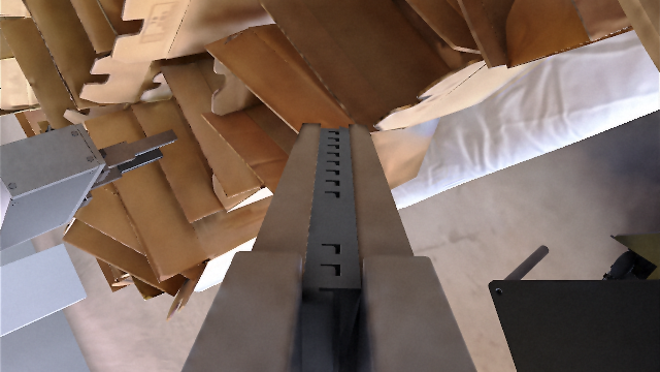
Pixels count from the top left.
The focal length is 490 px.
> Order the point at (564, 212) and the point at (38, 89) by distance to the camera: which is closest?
The point at (38, 89)
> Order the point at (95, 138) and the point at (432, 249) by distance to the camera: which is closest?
The point at (95, 138)
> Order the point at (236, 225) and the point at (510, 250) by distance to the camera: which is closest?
The point at (236, 225)
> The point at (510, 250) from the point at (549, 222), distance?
5.3 inches
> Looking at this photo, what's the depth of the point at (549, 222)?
43.9 inches
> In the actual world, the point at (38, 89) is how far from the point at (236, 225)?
14.0 inches
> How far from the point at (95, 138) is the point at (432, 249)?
39.9 inches
